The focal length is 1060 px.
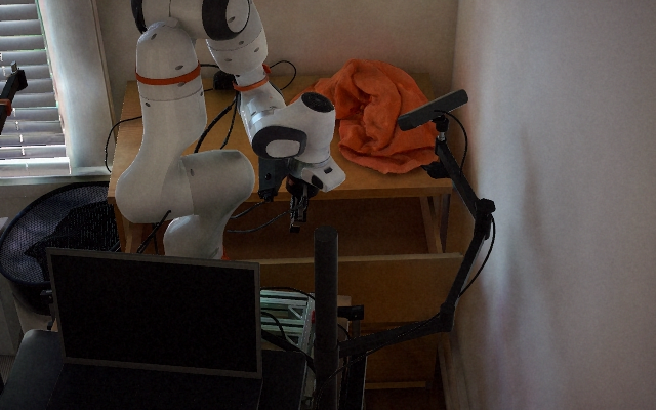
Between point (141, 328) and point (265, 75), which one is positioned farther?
point (265, 75)

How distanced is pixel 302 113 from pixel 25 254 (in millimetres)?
1073

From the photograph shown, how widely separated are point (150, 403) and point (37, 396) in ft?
0.672

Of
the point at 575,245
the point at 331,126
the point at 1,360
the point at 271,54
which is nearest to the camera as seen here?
the point at 575,245

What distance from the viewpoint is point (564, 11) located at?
1654 millimetres

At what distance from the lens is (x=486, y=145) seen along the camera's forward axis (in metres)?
2.372

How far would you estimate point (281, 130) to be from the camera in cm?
210.1

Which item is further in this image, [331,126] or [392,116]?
[392,116]

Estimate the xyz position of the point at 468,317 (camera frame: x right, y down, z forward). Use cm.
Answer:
(35.8, 28.5, 268.4)

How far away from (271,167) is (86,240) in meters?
0.833

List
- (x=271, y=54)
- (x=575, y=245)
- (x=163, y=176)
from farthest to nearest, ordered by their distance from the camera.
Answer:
(x=271, y=54), (x=163, y=176), (x=575, y=245)

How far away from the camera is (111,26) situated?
271.7cm

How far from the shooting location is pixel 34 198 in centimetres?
307.6

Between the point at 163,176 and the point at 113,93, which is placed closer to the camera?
the point at 163,176

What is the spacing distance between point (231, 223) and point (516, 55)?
964 millimetres

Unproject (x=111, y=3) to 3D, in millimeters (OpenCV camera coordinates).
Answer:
(-548, -509, 2674)

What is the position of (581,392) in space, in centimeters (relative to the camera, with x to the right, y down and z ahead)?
(38.5, 28.4, 160.7)

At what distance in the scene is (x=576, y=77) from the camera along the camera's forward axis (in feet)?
5.219

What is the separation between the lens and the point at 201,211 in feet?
6.284

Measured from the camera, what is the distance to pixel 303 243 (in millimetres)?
2641

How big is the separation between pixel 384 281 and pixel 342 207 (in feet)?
1.319

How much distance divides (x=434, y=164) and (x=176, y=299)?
23.23 inches

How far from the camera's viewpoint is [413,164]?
2505 millimetres
